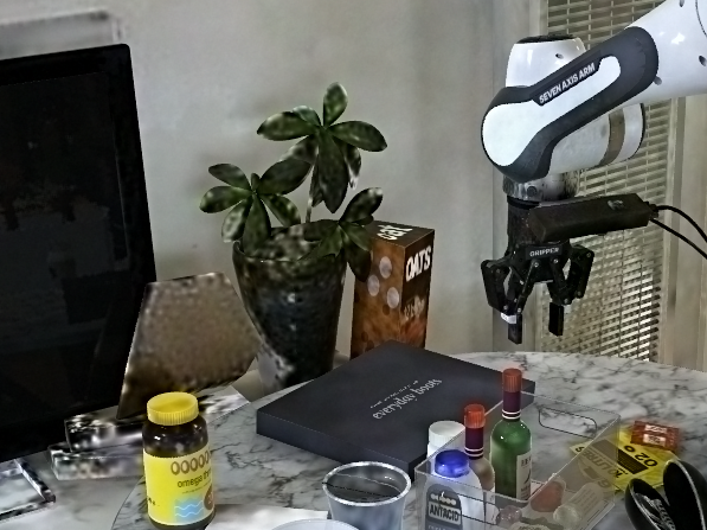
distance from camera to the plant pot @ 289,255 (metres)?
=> 2.37 m
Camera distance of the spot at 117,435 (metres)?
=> 2.31 m
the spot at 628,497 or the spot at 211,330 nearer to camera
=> the spot at 628,497
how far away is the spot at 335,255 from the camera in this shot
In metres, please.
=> 2.39 m
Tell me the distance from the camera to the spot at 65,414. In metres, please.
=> 2.33 m
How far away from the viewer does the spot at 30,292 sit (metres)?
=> 2.27 m
